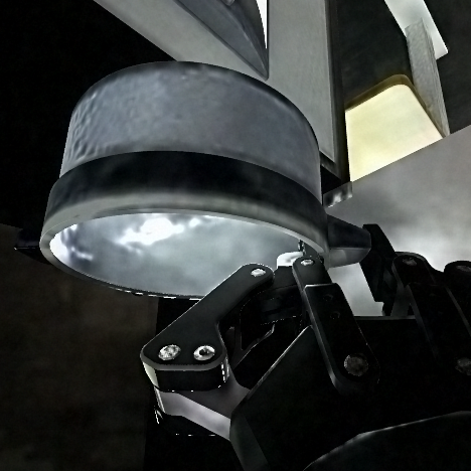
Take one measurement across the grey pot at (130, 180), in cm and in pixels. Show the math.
Physical span ≈ 11.4 cm
Edges: (64, 152), (351, 223)
Apparent span = sqrt((351 - 64)^2 + (223 - 152)^2) = 296 px
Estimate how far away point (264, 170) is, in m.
0.112
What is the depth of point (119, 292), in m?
0.402
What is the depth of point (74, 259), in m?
0.159
